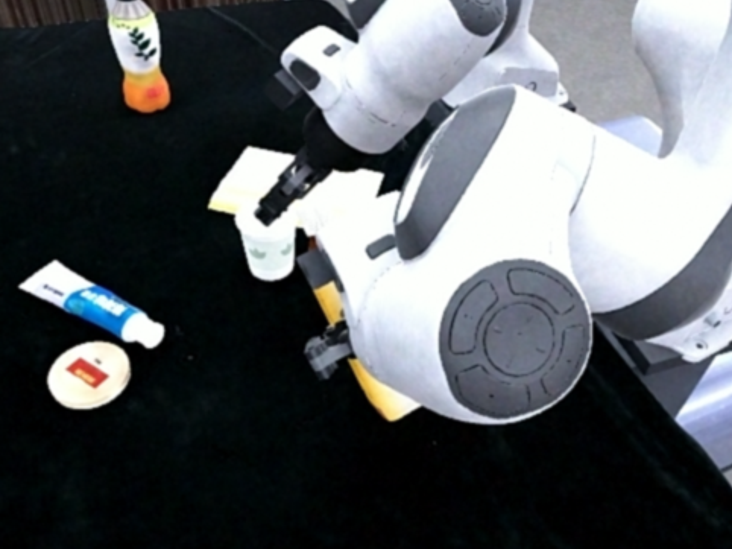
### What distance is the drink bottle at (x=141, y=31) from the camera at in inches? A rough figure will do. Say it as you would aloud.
thirty-nine inches

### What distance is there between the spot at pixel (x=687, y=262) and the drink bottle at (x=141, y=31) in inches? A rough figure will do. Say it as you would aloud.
thirty-five inches

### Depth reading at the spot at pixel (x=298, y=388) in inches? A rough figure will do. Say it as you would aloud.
twenty-nine inches

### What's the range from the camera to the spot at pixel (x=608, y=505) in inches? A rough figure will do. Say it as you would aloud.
twenty-five inches

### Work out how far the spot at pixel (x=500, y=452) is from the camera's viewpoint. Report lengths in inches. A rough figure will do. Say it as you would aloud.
twenty-seven inches

